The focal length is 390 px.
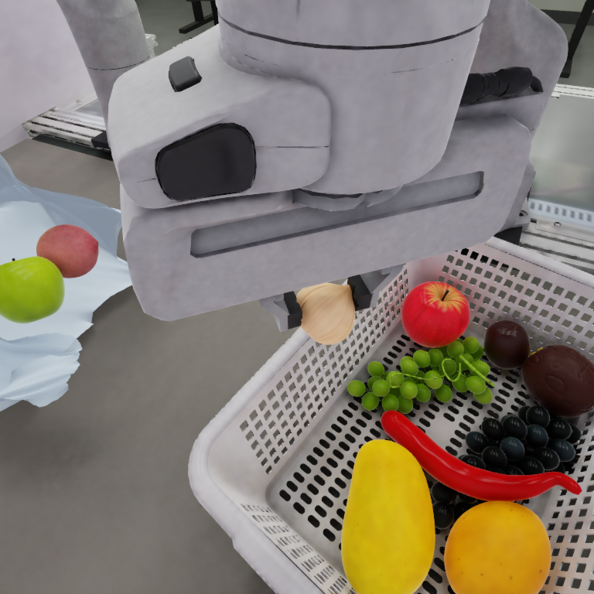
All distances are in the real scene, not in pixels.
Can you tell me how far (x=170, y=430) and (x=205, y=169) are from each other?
33.3 cm

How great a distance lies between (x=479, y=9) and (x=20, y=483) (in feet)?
1.553

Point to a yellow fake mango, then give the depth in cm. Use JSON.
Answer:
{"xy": [394, 484], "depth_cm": 29.3}

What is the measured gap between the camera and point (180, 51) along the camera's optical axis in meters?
0.147

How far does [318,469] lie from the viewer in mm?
353

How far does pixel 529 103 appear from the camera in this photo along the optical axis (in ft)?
0.596

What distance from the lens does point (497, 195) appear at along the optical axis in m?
0.201

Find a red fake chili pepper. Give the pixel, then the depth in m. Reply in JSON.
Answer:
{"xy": [402, 434], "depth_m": 0.345}

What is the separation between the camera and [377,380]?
0.378 m

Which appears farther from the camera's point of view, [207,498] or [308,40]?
[207,498]

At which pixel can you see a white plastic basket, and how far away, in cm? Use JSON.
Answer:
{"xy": [227, 469], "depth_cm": 28.7}

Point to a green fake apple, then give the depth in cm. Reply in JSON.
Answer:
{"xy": [30, 286], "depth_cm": 43.9}

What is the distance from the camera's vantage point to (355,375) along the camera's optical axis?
409 mm

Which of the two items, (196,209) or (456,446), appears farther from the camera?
(456,446)

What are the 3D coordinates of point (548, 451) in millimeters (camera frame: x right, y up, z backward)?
(207, -127, -324)

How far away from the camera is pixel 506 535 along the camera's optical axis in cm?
26.2

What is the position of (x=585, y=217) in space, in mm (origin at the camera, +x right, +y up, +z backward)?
(420, 115, -573)

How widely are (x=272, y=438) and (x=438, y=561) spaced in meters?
0.161

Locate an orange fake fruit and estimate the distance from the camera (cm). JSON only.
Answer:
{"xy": [513, 542], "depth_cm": 25.8}

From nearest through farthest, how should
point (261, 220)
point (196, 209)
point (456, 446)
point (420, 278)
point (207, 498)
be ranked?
point (196, 209) → point (261, 220) → point (207, 498) → point (456, 446) → point (420, 278)

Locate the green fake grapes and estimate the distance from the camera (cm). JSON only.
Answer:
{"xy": [467, 358], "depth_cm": 39.1}

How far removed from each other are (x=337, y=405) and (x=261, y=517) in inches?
5.64

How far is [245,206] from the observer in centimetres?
14.6
